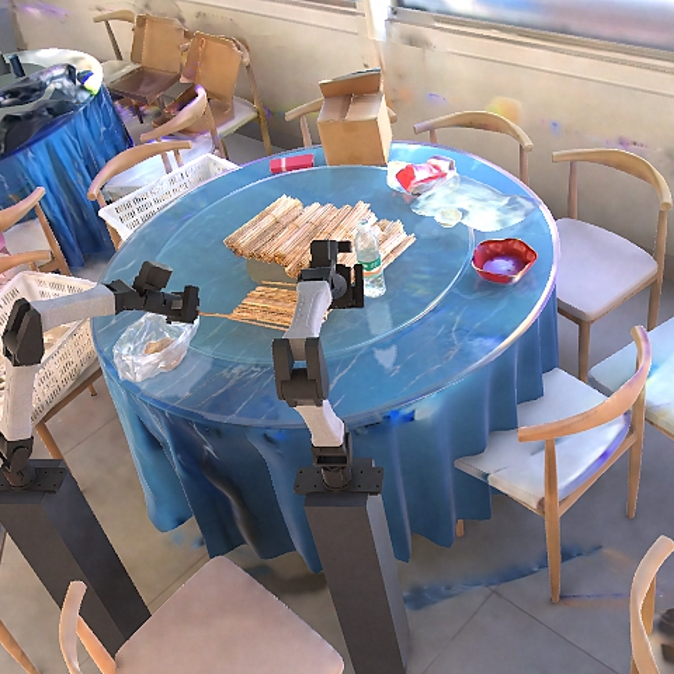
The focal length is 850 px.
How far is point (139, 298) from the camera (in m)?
2.00
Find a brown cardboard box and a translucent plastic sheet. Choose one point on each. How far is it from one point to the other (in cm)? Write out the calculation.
Brown cardboard box: at (364, 136), depth ≈ 284.4 cm
Translucent plastic sheet: at (447, 195), depth ≈ 263.0 cm
Difference in the image plane ≈ 34.2 cm
Depth difference = 284.4 - 263.0 = 21.4 cm
Straight-line distance = sqrt(difference in the image plane^2 + depth difference^2) = sqrt(34.2^2 + 21.4^2) = 40.3 cm
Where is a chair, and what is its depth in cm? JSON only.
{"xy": [562, 451], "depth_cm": 225.9}
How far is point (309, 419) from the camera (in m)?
1.69
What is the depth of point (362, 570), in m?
2.00
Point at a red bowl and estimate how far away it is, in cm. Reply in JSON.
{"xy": [506, 270], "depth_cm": 236.0}
